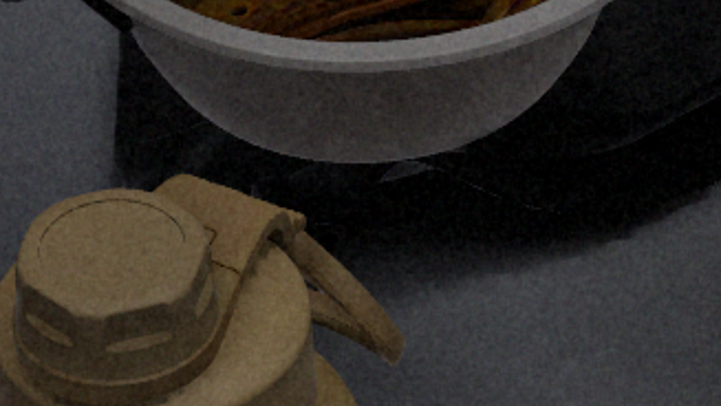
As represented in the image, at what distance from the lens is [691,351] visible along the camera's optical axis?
4.597 ft

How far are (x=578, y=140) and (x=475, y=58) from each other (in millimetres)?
264

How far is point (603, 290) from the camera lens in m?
1.421

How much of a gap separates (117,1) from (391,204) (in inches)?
11.47

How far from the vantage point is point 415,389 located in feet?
4.571

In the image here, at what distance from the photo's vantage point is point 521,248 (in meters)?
1.436

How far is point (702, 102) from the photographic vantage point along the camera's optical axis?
1436 millimetres

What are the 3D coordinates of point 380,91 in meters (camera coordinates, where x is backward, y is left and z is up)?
(-1.177, -0.005, 0.026)

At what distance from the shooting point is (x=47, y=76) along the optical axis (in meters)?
1.499

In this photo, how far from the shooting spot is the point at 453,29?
3.887 feet

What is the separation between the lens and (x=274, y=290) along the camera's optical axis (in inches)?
42.26

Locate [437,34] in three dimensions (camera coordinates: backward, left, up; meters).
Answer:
(-1.185, -0.018, 0.039)

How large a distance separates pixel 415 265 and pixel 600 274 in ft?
0.171

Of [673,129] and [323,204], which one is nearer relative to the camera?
[323,204]

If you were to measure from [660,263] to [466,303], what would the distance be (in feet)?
0.186

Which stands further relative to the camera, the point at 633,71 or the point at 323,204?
the point at 633,71

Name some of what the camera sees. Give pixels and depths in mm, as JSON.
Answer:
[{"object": "flat brown snack", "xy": [287, 3], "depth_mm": 1215}]
